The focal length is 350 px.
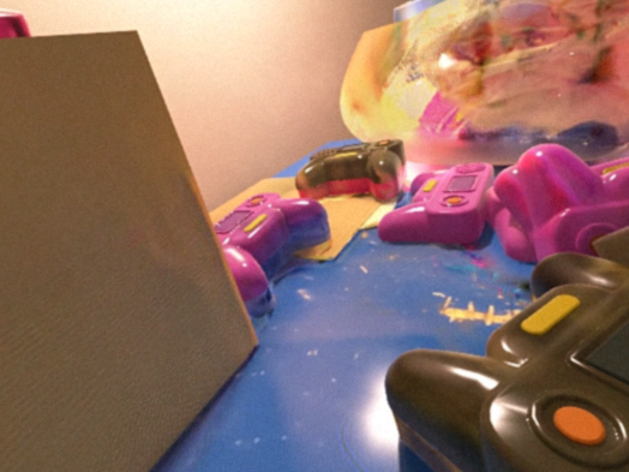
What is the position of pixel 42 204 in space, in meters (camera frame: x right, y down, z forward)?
(-0.091, -0.011, 0.112)

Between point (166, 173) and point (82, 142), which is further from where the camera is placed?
point (166, 173)

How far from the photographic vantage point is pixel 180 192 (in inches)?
6.25

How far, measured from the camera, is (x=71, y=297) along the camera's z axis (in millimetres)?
121

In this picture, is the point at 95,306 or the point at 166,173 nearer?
the point at 95,306

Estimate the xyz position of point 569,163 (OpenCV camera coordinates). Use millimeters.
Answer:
(129, -37, 184)

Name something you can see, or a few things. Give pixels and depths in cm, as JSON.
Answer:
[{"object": "dark brown controller", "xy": [621, 436], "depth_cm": 8.6}]

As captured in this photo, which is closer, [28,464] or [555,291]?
[28,464]

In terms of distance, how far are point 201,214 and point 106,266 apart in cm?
5.1

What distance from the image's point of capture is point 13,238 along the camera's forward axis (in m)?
0.106

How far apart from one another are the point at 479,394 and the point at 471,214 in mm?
168

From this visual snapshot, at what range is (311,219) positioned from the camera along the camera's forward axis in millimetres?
283

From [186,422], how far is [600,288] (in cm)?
18.4

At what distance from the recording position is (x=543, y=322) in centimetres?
12.3

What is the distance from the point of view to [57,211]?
0.116 m

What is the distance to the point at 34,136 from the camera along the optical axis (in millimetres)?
109

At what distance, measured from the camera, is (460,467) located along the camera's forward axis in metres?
0.111

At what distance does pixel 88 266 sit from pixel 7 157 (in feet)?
0.142
